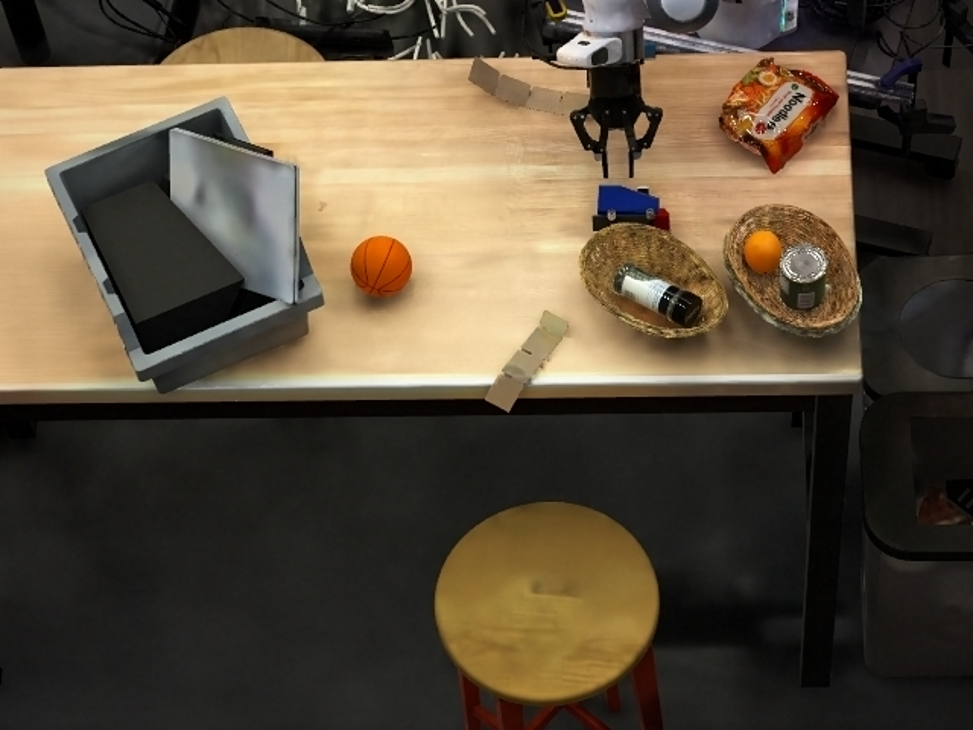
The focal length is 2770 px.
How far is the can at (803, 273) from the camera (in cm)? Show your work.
True size ≈ 9.9 cm
Opposite edges: (801, 313), (805, 243)
Size in pixels = √((805 − 801)² + (313 − 243)²) = 70 px
Distance from the camera = focal length × true size / size in pixels = 2770 × 9.9 / 70 = 391.8 cm
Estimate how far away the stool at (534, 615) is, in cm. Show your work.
True size ≈ 32.9 cm
Opposite edges: (434, 615), (658, 615)
Size in pixels = 658 − 434 = 224 px
Distance from the camera = focal length × true size / size in pixels = 2770 × 32.9 / 224 = 406.8 cm
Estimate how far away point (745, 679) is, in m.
4.755
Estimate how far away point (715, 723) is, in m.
4.714
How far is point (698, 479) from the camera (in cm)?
497.7
